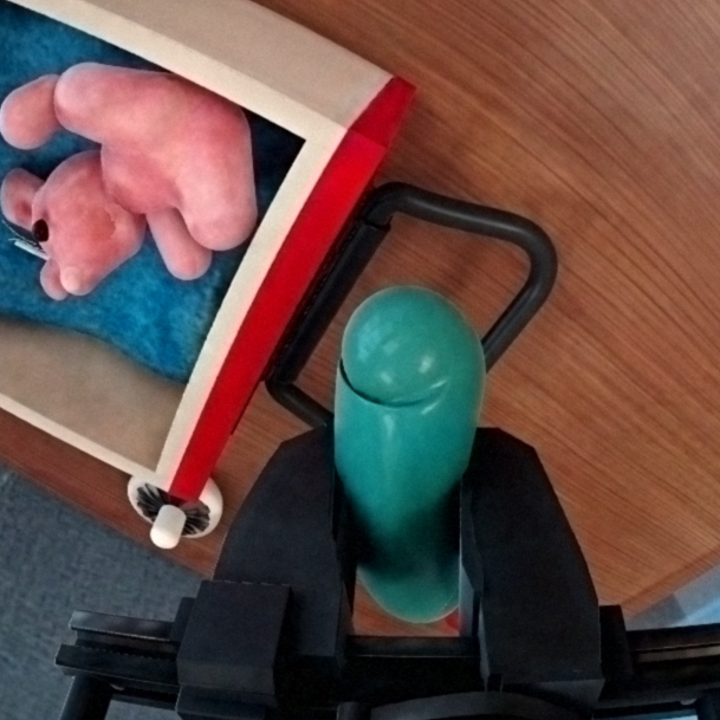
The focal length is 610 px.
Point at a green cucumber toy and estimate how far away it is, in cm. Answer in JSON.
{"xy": [386, 403], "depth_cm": 8.0}
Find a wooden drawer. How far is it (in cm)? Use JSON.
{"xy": [287, 69], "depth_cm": 10.9}
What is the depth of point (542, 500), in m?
0.088
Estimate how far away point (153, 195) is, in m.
0.110
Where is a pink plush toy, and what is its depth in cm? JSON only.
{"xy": [208, 193], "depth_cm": 10.5}
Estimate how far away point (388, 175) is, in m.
0.188
